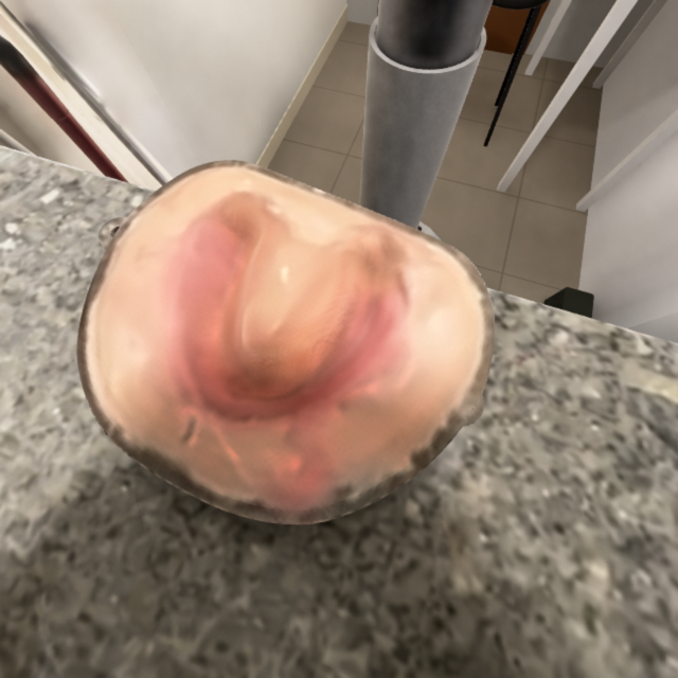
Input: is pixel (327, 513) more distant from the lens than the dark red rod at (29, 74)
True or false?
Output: False
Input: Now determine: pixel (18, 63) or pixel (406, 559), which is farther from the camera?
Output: Pixel (18, 63)
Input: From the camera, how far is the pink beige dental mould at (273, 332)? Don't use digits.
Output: Seven centimetres
